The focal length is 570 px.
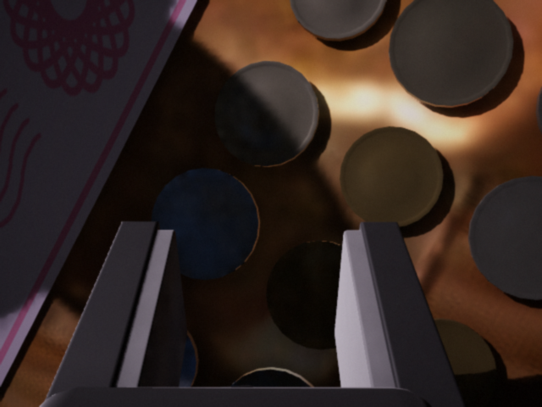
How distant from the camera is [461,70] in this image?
12.6 cm

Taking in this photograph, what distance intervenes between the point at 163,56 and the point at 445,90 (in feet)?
0.221

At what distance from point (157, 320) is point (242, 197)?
0.176 feet

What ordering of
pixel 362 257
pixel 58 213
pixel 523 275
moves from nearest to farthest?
pixel 362 257 → pixel 523 275 → pixel 58 213

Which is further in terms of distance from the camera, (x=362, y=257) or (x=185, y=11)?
(x=185, y=11)

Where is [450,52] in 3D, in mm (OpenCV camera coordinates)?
(40, -34, 127)

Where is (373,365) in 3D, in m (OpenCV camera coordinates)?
(0.014, 0.022, 0.076)

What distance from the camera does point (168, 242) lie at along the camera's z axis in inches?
3.82

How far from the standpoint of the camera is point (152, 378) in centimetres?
8.1

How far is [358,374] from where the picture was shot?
8.4cm

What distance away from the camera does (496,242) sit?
124 millimetres

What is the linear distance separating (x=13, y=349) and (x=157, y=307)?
8.0 cm

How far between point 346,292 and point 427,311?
0.056 ft

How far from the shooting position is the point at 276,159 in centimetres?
13.3

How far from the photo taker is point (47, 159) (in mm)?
145

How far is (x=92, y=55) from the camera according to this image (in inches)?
5.64

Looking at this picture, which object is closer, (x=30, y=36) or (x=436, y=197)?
(x=436, y=197)
